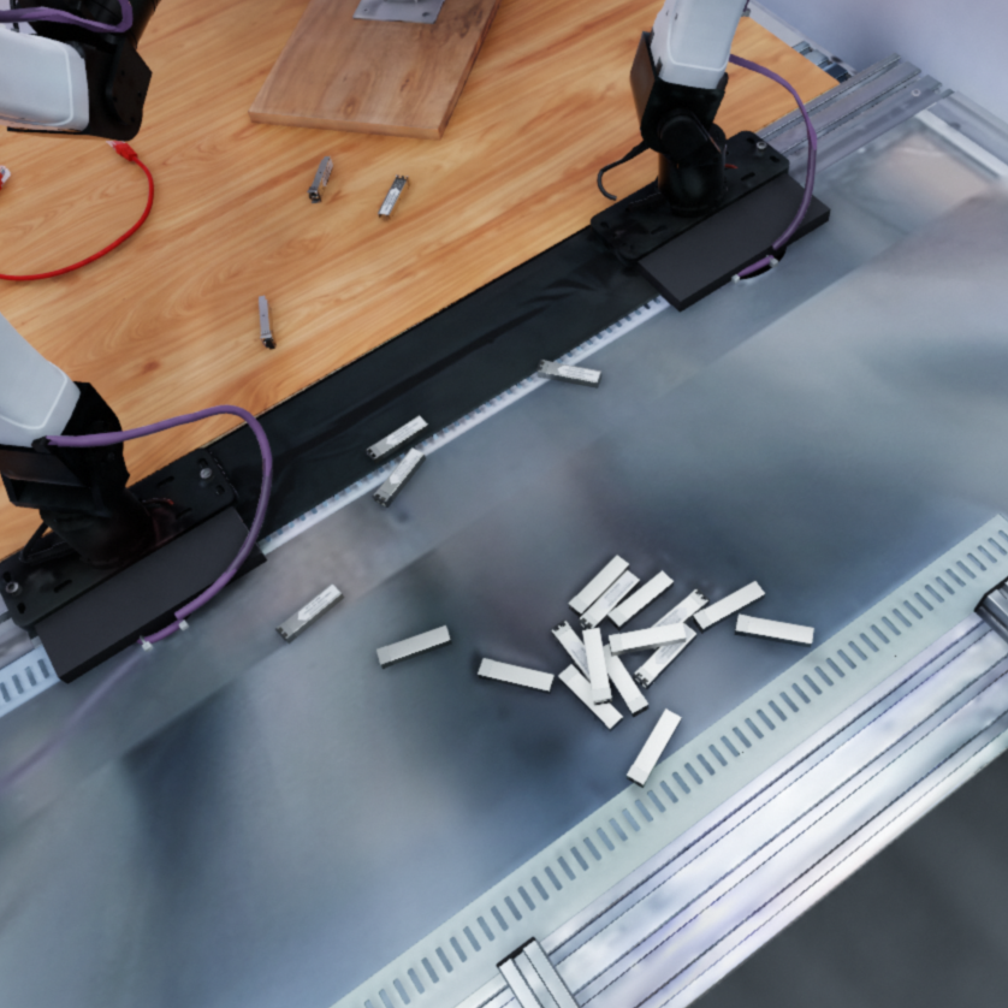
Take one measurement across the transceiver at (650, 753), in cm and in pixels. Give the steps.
Real size ≈ 5.8 cm
Edges: (634, 783), (673, 713)
Apparent size = √((673 - 634)² + (783 - 713)²) = 80 px
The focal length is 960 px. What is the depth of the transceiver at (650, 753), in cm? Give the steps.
Distance from the camera = focal length · real size / apparent size = 960 · 5.8 / 80 = 69.6 cm
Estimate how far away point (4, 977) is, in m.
0.662
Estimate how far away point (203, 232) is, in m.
0.997
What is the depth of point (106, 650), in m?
0.760
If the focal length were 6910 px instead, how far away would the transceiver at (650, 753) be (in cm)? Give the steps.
Distance from the camera = focal length · real size / apparent size = 6910 · 5.8 / 80 = 501.0 cm
